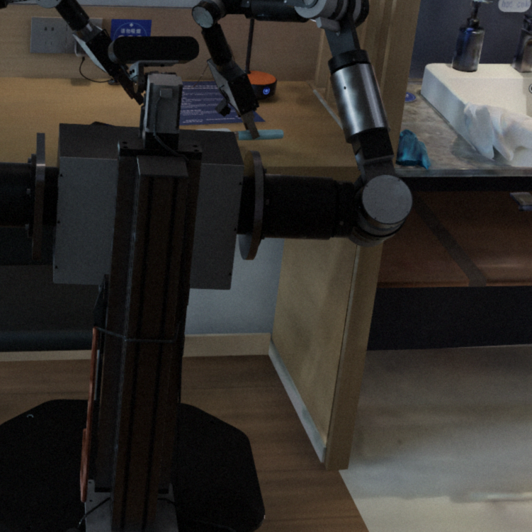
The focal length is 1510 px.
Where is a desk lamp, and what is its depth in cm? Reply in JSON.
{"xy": [258, 82], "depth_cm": 355.3}
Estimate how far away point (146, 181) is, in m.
2.46
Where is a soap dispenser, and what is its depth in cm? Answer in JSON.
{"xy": [465, 33], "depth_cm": 364.0}
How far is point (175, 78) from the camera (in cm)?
251.1
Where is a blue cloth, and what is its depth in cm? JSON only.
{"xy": [411, 152], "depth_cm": 325.4}
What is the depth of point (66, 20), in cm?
298.0
